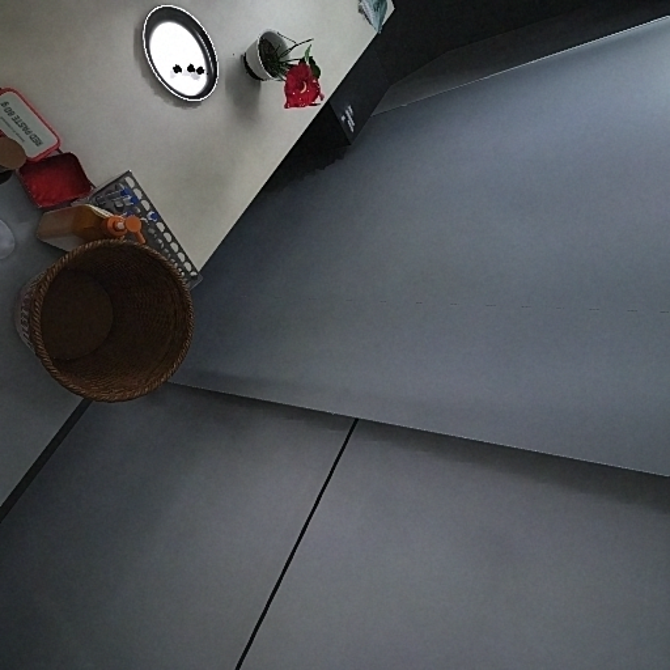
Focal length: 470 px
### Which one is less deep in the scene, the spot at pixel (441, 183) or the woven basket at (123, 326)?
That would be the woven basket at (123, 326).

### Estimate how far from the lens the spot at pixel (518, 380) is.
About 868 mm.

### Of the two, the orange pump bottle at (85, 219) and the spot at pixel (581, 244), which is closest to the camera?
It looks like the orange pump bottle at (85, 219) is nearer.

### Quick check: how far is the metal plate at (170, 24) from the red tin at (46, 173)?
Close to 481 mm.

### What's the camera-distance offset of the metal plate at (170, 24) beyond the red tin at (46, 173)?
Estimated 181 mm.

